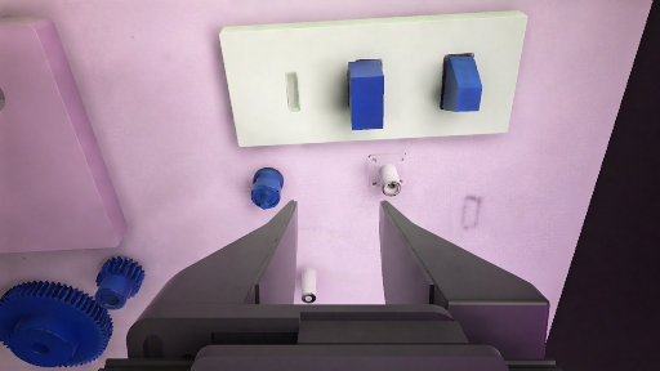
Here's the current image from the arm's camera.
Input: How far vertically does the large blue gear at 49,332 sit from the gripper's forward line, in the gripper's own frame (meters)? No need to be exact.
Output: 0.08 down
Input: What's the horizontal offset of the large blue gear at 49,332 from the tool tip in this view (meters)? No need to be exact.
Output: 0.15 to the left
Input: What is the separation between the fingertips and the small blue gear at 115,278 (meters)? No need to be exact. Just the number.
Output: 0.14
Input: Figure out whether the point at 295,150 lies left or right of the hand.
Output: left
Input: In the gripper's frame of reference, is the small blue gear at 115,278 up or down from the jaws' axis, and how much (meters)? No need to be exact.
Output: 0.05 down
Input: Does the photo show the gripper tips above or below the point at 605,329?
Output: Above
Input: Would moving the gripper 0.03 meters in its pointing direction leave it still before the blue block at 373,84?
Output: No
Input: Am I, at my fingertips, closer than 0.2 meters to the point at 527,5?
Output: Yes
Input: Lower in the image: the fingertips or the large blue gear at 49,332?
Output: The large blue gear at 49,332
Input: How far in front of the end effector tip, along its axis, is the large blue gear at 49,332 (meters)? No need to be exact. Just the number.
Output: 0.06
